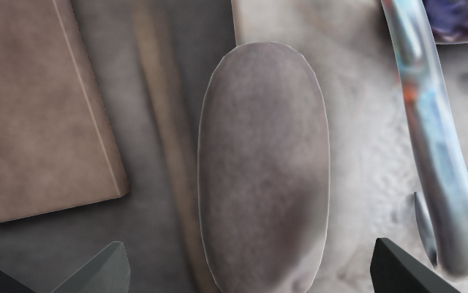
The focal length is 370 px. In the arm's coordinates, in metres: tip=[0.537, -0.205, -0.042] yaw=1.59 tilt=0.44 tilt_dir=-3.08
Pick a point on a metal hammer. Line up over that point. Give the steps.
Metal hammer: pixel (446, 233)
Where the gripper would land: (249, 218)
Offset right in the picture ~ 0.069 m
Offset up in the picture ~ -0.003 m
Picture right, in the arm's axes = (cos(yaw), sin(yaw)) = (cos(1.59), sin(1.59)) = (-0.019, 1.000)
Picture up, in the arm's axes = (-sin(yaw), cos(yaw)) = (-1.000, -0.019)
Move = offset right * picture right + offset up * picture up = 0.069 * (-0.019, 1.000) + (-0.003) * (-1.000, -0.019) = (0.002, 0.069) m
Goal = tip + move = (0.537, -0.205) + (0.002, 0.069) = (0.539, -0.136) m
Length of the move = sqrt(0.002**2 + 0.069**2) = 0.069 m
Lined up already (within 0.02 m)? 0.069 >= 0.02, so no
